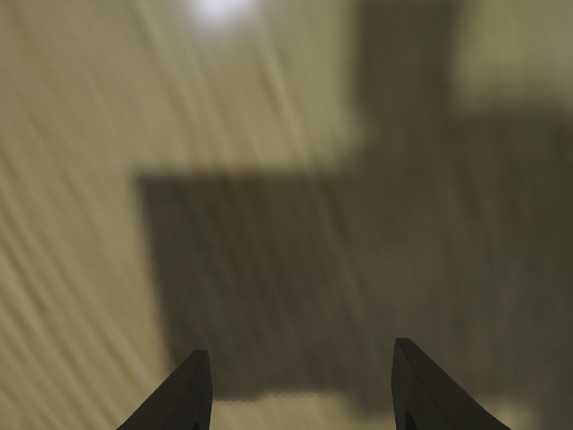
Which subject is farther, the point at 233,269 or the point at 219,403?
the point at 219,403

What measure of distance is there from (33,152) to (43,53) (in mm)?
23

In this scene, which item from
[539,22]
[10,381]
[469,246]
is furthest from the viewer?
[10,381]

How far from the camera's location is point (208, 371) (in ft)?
0.369

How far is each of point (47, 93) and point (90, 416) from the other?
0.099m

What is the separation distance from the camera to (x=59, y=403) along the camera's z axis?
15.2 centimetres

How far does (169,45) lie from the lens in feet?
0.334

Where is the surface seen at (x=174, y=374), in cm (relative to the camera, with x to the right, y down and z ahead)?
(-2.2, 3.1, 9.8)

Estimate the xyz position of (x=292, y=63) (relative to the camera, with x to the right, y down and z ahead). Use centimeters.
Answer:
(0.1, -3.1, 10.3)

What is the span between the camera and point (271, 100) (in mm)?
107

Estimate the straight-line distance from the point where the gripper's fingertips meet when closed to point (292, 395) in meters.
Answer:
0.040

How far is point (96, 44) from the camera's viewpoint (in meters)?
0.102

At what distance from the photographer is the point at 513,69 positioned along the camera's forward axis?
0.339ft

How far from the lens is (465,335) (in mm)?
137

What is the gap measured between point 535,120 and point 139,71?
0.084 m

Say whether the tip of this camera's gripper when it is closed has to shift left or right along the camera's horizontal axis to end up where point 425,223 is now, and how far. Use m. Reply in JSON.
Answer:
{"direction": "right", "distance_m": 0.030}

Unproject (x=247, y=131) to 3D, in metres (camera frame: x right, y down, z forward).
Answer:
(-0.008, -0.018, 0.110)

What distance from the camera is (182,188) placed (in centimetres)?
11.7

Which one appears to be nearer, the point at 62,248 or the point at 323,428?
the point at 62,248

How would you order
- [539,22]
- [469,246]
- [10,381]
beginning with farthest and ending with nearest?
[10,381]
[469,246]
[539,22]

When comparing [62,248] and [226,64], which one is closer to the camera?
[226,64]

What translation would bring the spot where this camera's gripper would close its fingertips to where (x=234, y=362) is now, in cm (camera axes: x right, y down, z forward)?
(-1.8, 0.8, 2.9)

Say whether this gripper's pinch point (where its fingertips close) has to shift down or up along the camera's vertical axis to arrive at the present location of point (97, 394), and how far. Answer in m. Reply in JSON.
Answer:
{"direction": "down", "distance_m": 0.019}

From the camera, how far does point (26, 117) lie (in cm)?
10.9

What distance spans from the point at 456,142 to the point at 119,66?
7.3cm

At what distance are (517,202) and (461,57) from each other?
0.037 m

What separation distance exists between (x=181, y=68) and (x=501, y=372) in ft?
0.385
